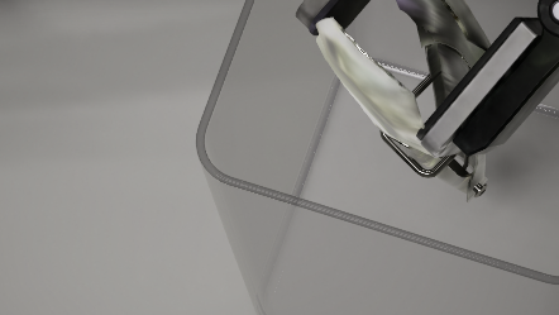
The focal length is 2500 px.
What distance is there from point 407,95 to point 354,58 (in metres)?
0.014

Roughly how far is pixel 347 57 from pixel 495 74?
0.109ft

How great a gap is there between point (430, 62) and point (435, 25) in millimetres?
31

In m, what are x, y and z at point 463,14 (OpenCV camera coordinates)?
(0.041, -0.032, 0.552)

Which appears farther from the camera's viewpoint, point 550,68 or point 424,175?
point 424,175

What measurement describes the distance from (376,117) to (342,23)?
0.024 metres

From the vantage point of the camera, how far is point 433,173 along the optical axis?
2.143ft

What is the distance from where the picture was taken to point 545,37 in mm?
554

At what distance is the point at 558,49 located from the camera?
0.553 metres

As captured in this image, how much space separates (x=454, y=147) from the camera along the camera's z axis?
0.572m

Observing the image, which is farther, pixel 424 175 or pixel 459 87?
pixel 424 175

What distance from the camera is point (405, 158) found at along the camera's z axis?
25.79 inches

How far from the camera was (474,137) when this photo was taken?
22.13 inches

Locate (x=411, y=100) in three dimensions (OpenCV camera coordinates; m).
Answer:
(0.029, -0.013, 0.551)

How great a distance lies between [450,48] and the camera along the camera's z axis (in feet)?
2.045

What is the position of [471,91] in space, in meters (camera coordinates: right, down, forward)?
(0.043, -0.015, 0.557)

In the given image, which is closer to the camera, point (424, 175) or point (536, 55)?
point (536, 55)

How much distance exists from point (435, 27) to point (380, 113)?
1.94 inches

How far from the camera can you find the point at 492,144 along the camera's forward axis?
0.564 metres

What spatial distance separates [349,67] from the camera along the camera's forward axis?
1.819ft

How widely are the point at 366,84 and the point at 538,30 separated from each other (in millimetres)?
40
